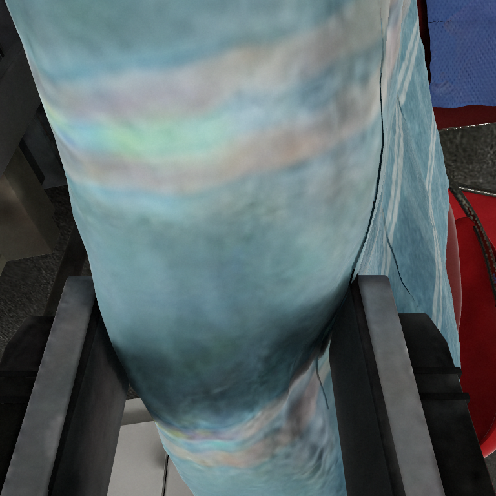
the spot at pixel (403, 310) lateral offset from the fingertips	58mm right
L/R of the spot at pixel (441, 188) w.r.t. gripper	Right
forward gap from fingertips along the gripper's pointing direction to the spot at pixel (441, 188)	218mm
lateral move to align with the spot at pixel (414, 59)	90mm right
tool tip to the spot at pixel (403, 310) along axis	75mm
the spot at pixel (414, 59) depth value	302mm
